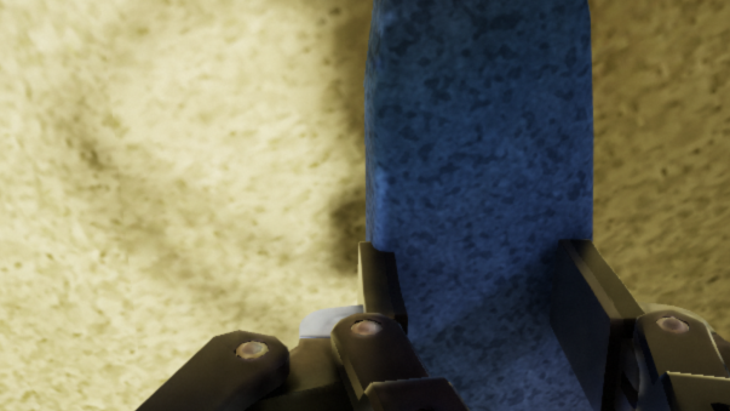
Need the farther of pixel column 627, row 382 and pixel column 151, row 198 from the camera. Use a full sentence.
Between pixel column 627, row 382 and pixel column 151, row 198, the one lying at greater depth is pixel column 151, row 198.
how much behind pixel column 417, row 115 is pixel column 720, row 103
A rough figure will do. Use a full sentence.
The extra depth of pixel column 720, row 103 over pixel column 417, row 115 is 3in.
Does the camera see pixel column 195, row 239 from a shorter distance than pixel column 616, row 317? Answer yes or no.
No
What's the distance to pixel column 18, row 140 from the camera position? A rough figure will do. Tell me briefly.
The camera is separated from pixel column 18, row 140 by 9in.
